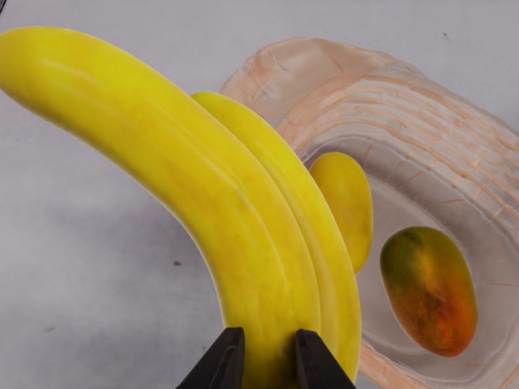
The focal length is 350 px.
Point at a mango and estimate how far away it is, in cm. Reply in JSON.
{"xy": [417, 286], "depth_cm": 28.5}
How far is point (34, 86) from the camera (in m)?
0.12
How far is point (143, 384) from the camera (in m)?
0.30
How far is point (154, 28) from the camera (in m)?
0.40
